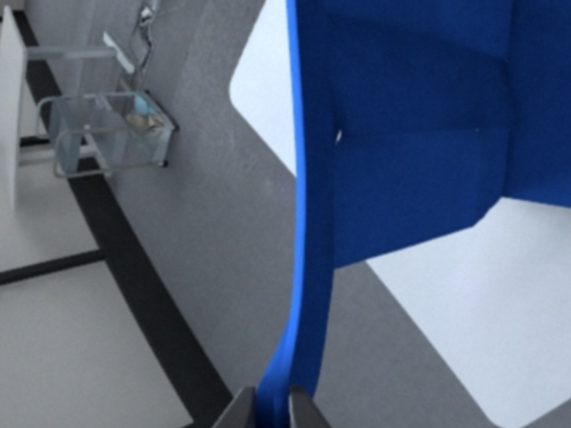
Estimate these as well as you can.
How far into the scene is the spot at pixel (334, 289), counting from the camera? 178.6 centimetres.
closest to cam between the spot at pixel (415, 214) and the spot at pixel (550, 54)? The spot at pixel (415, 214).
What's the depth to the spot at pixel (531, 65)? 41.3 centimetres.
Say the depth of the spot at pixel (271, 191). 196.3 centimetres.
how far between the spot at pixel (516, 119) and the spot at pixel (531, 65) 6.1 centimetres.
